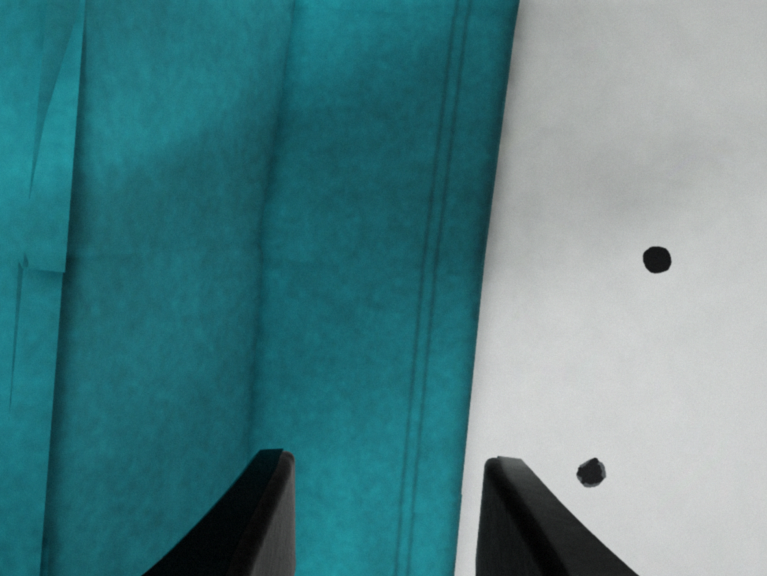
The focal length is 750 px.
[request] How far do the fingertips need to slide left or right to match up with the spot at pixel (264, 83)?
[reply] Left: 3.4 centimetres
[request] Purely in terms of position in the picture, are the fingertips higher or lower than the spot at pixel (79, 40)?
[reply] Lower
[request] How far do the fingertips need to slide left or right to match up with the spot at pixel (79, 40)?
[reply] Left: 6.6 centimetres
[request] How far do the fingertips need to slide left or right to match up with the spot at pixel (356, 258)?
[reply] Left: 0.8 centimetres
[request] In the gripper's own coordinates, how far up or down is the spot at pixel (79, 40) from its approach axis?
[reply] Up: 7.0 centimetres
